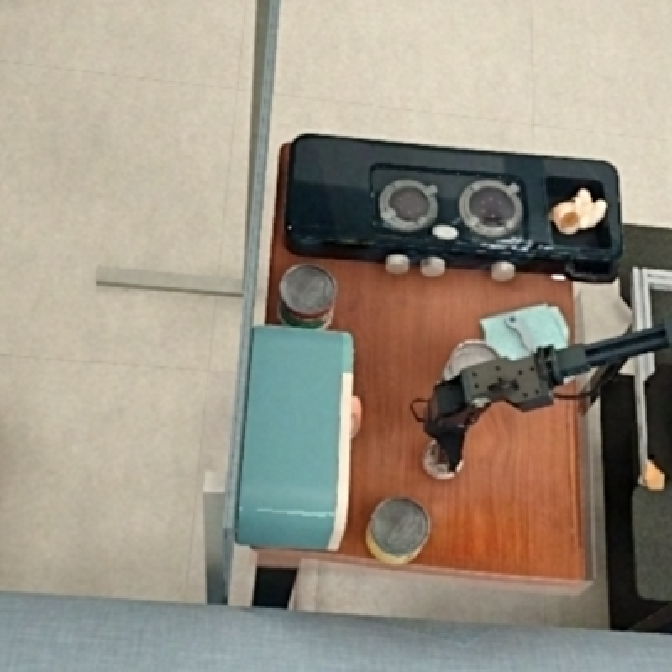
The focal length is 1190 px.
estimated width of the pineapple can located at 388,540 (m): 0.07
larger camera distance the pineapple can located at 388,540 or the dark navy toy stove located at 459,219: dark navy toy stove
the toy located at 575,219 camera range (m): 1.51
